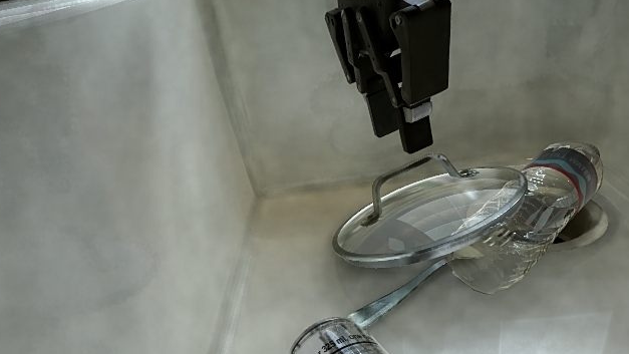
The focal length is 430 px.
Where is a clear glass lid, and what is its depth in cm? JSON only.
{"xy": [474, 198], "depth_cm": 32.5}
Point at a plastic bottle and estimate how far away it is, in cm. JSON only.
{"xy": [548, 215], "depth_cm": 31.9}
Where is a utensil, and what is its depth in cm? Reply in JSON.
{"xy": [389, 302], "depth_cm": 33.0}
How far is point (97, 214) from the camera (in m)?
0.21
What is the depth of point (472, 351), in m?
0.28
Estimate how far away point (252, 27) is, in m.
0.43
